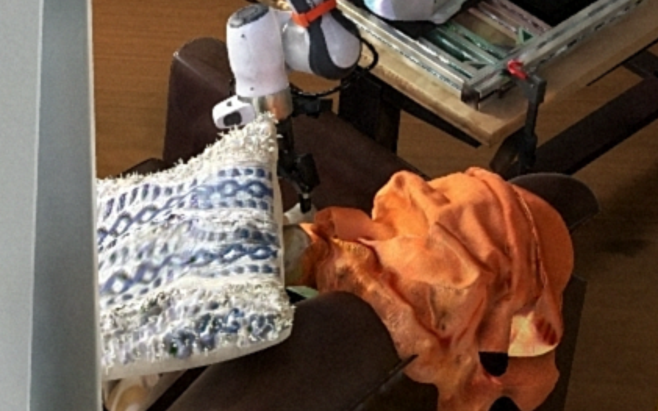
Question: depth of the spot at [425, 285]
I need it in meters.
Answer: 2.90 m

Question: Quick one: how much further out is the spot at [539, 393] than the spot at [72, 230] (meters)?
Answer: 0.70 m

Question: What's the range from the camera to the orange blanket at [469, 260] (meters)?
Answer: 2.90 m

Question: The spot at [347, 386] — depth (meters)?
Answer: 2.80 m

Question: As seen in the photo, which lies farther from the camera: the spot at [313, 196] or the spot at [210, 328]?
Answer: the spot at [313, 196]

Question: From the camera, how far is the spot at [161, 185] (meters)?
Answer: 3.03 m

